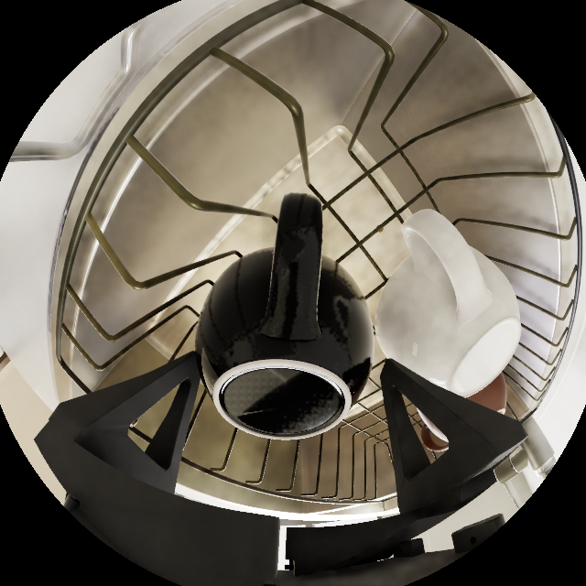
Relative to the camera, is the dark wire sink rack at (109, 157) nearer than the black mug at (256, 362)?
[1] No
[2] Yes
=> [2]
Relative to the camera, is pixel (243, 268) nearer than pixel (315, 310)?
[1] No
[2] Yes
=> [1]
Relative to the camera, is pixel (154, 371) nearer than pixel (527, 349)?
[1] Yes
[2] No
=> [1]
Could you estimate how far the white mug at (428, 309) is from the camera?
[1] 33.7 centimeters
[2] 21.7 centimeters
[3] 14.0 centimeters
[4] 9.0 centimeters
=> [4]
What's the camera's distance to pixel (238, 407)?
[1] 16.3 centimeters
[2] 8.3 centimeters
[3] 4.2 centimeters
[4] 2.2 centimeters
=> [2]
